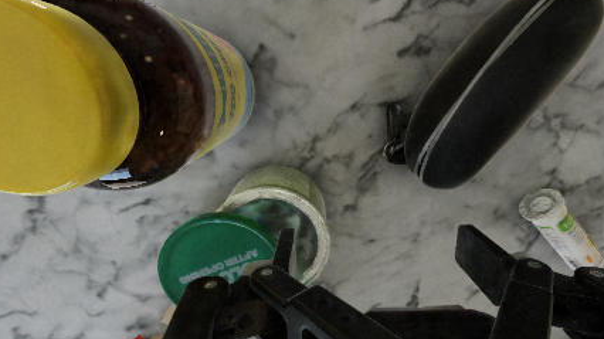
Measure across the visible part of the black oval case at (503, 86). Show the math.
Physical size ≈ 6.4 cm
Edges: (461, 44), (532, 116)
Apparent size = √((532 − 461)² + (116 − 44)²) = 101 px
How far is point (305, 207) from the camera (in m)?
0.201
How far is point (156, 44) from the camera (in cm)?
10.4
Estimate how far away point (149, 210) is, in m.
0.259
